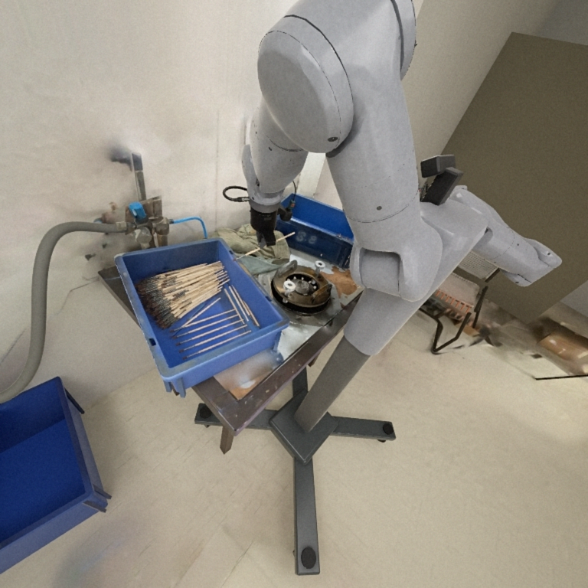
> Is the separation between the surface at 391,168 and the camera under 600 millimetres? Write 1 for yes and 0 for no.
1
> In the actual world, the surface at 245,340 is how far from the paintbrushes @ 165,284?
375 millimetres
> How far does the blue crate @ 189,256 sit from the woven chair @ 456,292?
1885 millimetres
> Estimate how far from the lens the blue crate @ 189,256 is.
820 millimetres
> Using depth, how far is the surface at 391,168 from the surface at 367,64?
87 millimetres
